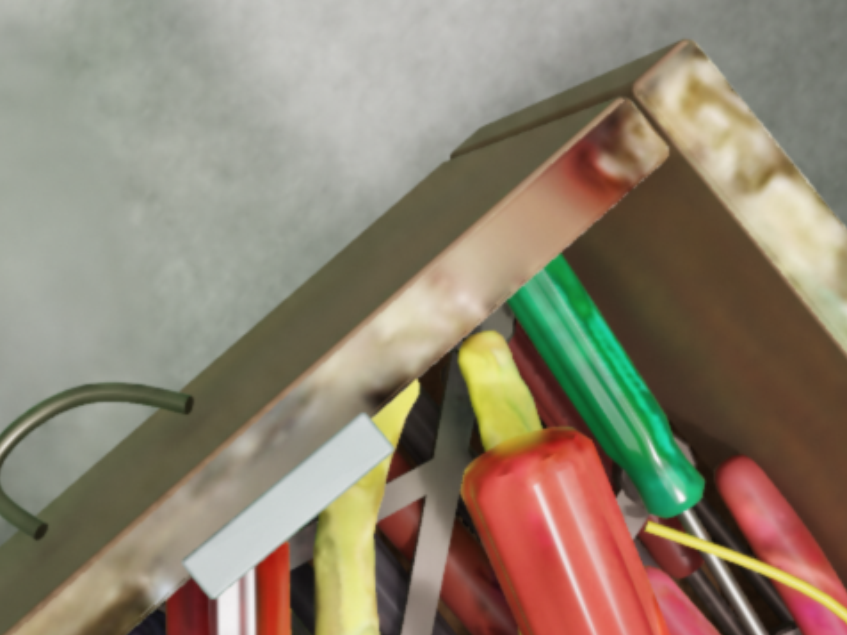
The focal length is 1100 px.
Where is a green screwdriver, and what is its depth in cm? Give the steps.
Location: (613, 397)
Edge pixels: (589, 428), (649, 388)
Apparent span = sqrt((649 - 589)^2 + (428 - 388)^2) = 72 px
Actual span: about 1.6 cm
Depth = focal length * actual span / apparent span = 1100 * 1.6 / 72 = 24.4 cm
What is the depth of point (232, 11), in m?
0.733
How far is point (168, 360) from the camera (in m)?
0.760
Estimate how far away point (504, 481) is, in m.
0.215
